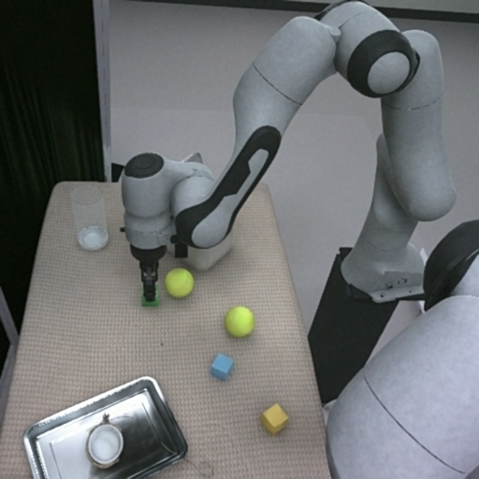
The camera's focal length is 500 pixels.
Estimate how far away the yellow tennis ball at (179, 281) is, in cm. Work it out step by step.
Real span ≈ 6.5 cm
Edge pixels: (179, 268), (179, 297)
Span in the image = 297 - 268 = 29 px
Distance = focal length * real span / span in the image = 500 * 6.5 / 29 = 112.1 cm
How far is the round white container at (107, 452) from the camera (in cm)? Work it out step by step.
Real span ≈ 7.8 cm
Edge pixels: (97, 466), (110, 423)
Span in the image = sqrt((110 - 97)^2 + (466 - 423)^2) = 45 px
Distance = focal length * real span / span in the image = 500 * 7.8 / 45 = 86.7 cm
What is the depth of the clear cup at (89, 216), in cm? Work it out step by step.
Real span ≈ 16.7 cm
Edge pixels: (85, 183), (93, 249)
Span in the image = sqrt((93 - 85)^2 + (249 - 183)^2) = 66 px
Distance = focal length * real span / span in the image = 500 * 16.7 / 66 = 126.5 cm
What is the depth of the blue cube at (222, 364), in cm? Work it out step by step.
Real span ≈ 4.9 cm
Edge pixels: (216, 377), (227, 356)
Span in the image = sqrt((227 - 216)^2 + (377 - 356)^2) = 24 px
Distance = focal length * real span / span in the image = 500 * 4.9 / 24 = 102.1 cm
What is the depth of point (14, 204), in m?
1.463
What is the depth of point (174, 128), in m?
2.839
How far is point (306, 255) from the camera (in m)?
2.250
